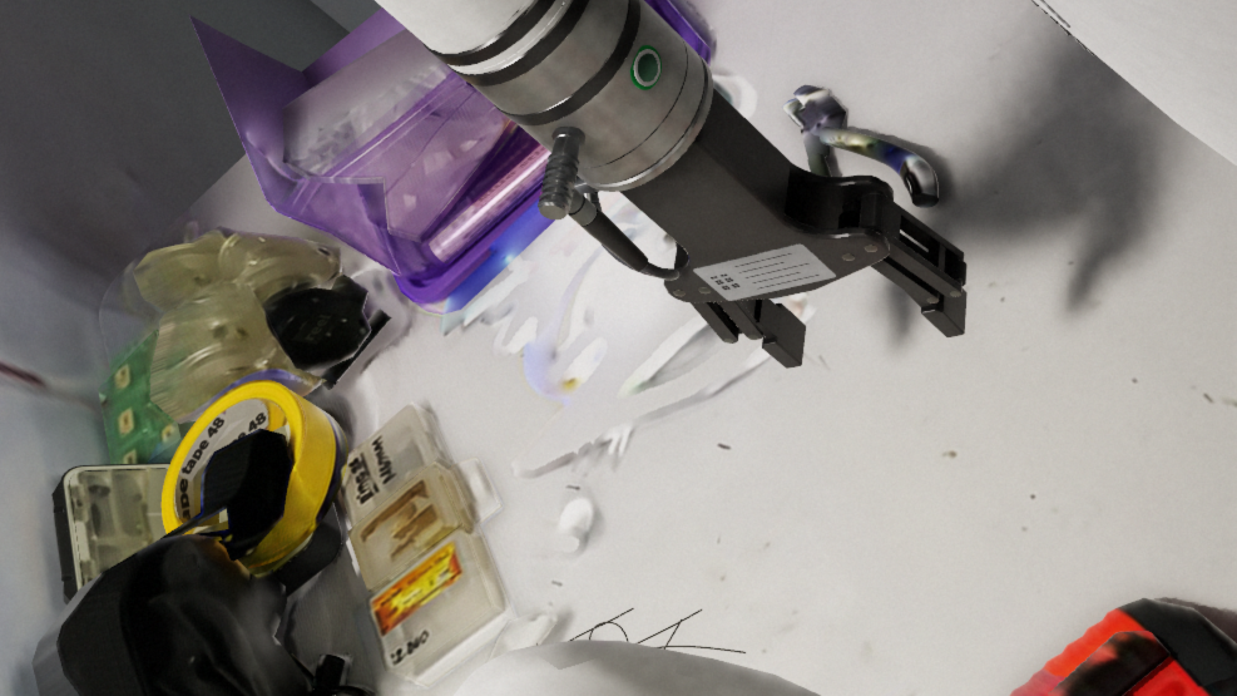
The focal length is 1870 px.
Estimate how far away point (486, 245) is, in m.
0.958
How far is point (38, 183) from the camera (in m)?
1.288
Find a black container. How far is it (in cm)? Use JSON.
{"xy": [211, 638], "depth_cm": 83.0}
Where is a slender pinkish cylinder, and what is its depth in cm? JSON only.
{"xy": [486, 205], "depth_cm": 95.3}
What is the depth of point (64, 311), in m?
1.190
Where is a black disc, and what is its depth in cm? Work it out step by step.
Pixel: (322, 344)
Edge pixels: (290, 357), (354, 282)
Size in pixels = √((354 - 290)² + (357 - 282)²) = 99 px
Actual size ≈ 5.2 cm
Depth = focal length × actual size / size in pixels = 1870 × 5.2 / 99 = 98.2 cm
